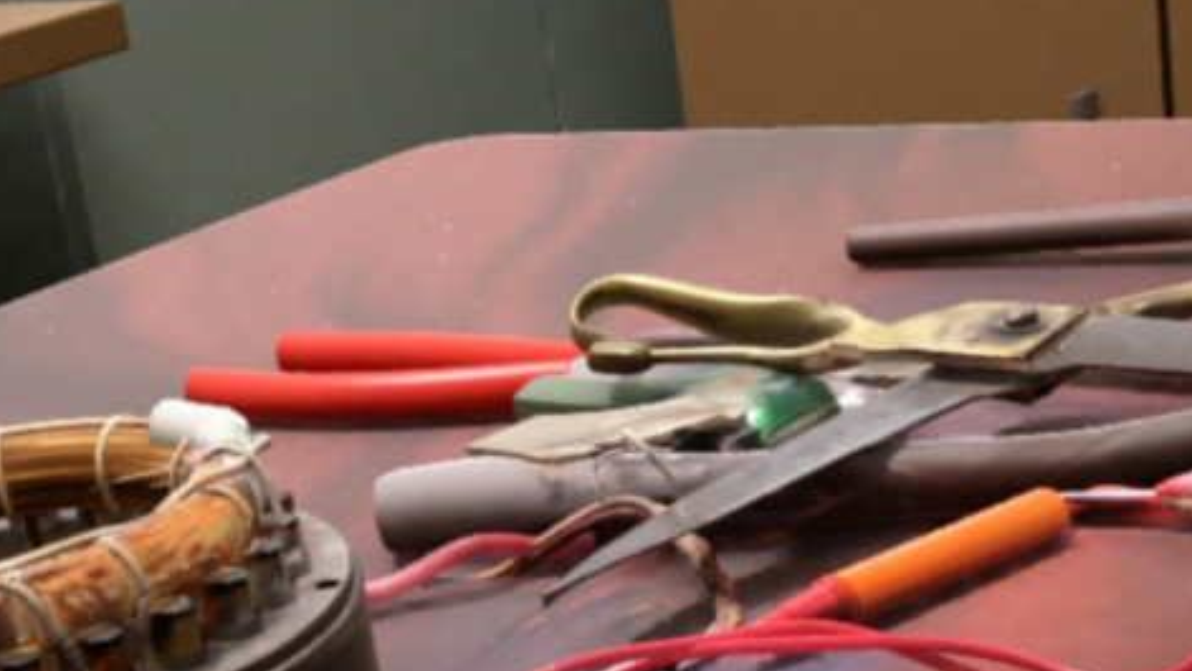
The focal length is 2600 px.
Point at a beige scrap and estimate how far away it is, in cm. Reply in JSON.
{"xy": [563, 441], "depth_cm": 53.4}
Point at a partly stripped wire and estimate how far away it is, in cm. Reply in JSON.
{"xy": [441, 560], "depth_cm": 51.4}
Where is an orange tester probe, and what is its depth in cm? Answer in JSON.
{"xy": [897, 565], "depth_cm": 47.2}
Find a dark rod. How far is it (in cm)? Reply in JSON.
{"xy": [1046, 229], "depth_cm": 67.2}
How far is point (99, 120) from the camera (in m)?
1.550
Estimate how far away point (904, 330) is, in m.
0.542
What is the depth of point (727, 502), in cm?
49.1
